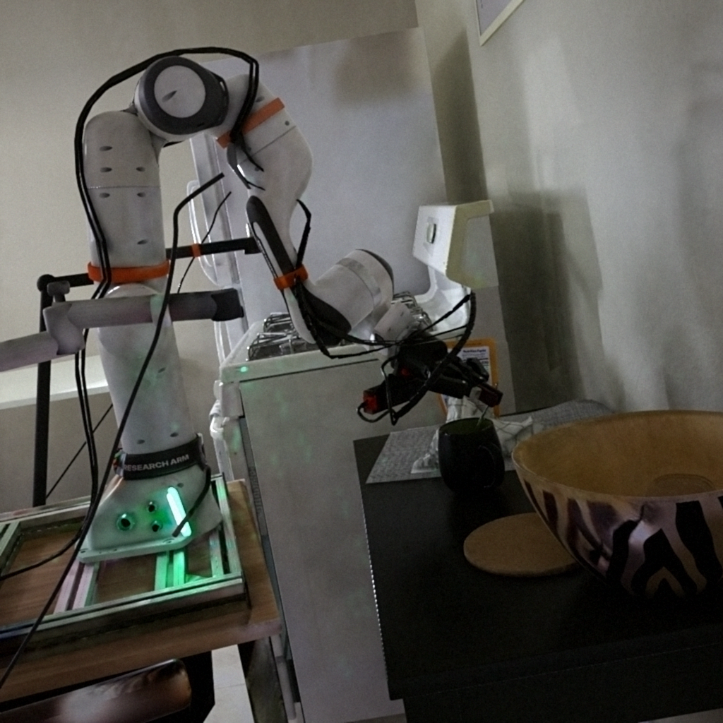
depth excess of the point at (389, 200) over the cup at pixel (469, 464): 4.2 ft
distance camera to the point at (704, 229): 3.6 ft
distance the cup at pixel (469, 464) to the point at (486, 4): 4.5 ft
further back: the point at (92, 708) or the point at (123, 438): the point at (123, 438)
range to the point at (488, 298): 6.0 ft
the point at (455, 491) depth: 4.3 ft
